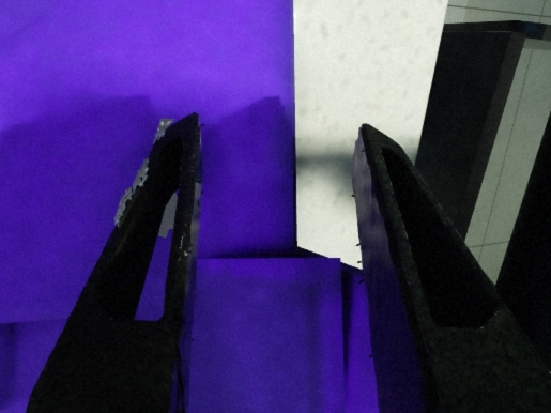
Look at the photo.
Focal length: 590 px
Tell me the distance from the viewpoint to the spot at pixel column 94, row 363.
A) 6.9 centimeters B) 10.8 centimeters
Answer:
A
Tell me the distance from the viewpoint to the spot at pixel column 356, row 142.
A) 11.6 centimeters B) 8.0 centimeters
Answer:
A
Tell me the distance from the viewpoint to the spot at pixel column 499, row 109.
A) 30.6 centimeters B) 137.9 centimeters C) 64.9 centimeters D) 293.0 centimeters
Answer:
A
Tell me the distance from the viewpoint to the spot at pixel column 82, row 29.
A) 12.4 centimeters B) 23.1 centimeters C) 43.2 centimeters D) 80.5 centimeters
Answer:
A
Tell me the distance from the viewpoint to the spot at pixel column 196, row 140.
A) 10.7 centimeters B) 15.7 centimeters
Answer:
A
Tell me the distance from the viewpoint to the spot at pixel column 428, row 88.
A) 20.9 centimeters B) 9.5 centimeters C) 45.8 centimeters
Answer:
A
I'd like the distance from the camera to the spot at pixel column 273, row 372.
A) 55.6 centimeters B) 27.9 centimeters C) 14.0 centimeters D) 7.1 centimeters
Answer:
C
